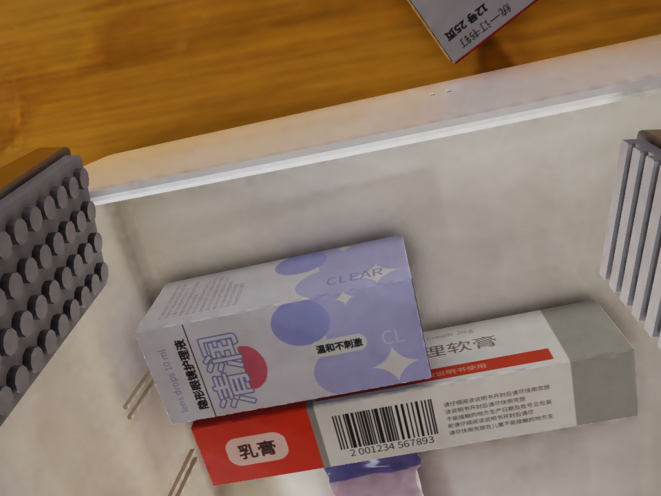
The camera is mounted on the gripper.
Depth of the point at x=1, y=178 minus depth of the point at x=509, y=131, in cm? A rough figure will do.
about -12cm

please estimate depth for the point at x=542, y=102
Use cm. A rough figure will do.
about 11cm

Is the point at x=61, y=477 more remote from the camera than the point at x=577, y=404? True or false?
false

